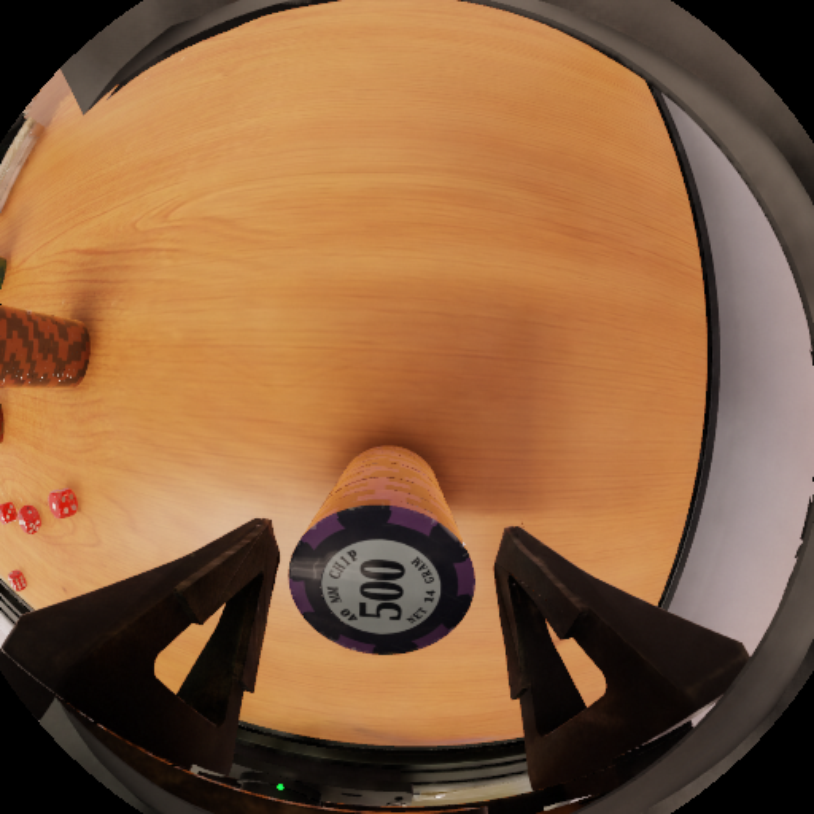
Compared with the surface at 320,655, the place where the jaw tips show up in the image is higher.
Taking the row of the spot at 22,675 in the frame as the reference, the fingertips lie above it.
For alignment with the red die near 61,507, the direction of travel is left.
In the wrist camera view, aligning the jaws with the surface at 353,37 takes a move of 0.02 meters left and 0.25 meters up.
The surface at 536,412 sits 0.08 meters from the gripper's fingertips.
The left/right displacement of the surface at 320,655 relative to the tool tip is 0.04 meters left.
